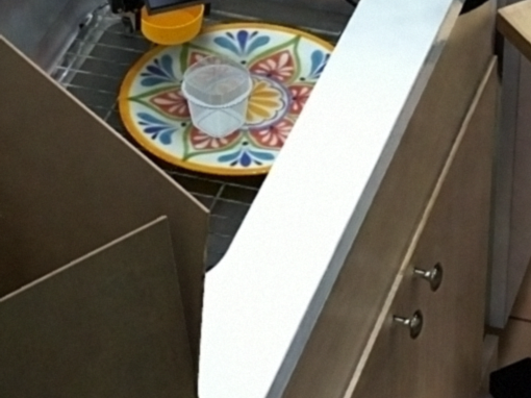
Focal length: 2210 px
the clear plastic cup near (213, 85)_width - 0.07 m
